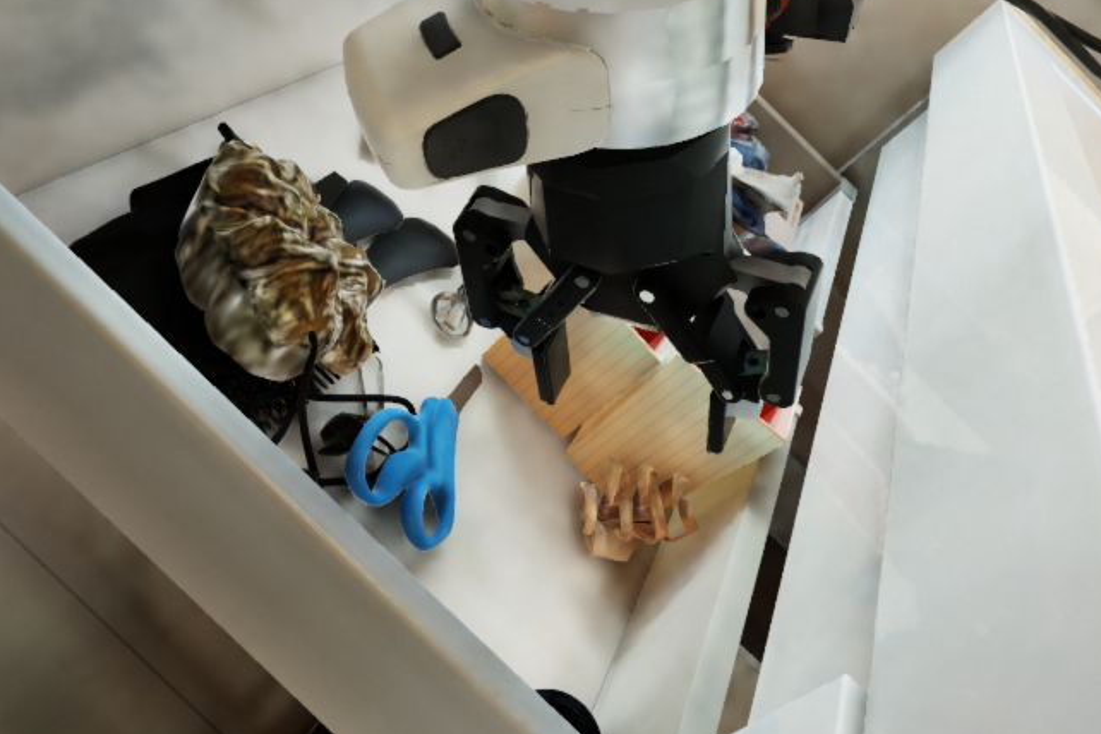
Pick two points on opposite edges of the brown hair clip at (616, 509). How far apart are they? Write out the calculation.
Physical span ~ 5.2 cm
Edge pixels: (579, 516), (680, 497)
Span in the image = sqrt((680 - 579)**2 + (516 - 497)**2) = 103 px
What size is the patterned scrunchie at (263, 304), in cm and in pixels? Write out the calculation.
Physical span ~ 10.2 cm
Edge pixels: (202, 178), (345, 375)
Span in the image = sqrt((345 - 202)**2 + (375 - 178)**2) = 243 px
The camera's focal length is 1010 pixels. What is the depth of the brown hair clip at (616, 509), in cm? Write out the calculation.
Distance = focal length * physical span / span in the image = 1010 * 5.2 / 103 = 51.0 cm
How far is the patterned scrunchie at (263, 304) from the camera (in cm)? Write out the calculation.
Distance = focal length * physical span / span in the image = 1010 * 10.2 / 243 = 42.4 cm
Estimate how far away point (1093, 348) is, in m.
0.29
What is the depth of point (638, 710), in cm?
40.6
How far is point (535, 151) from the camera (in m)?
0.29
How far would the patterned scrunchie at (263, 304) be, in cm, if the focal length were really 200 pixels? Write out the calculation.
Distance = focal length * physical span / span in the image = 200 * 10.2 / 243 = 8.4 cm
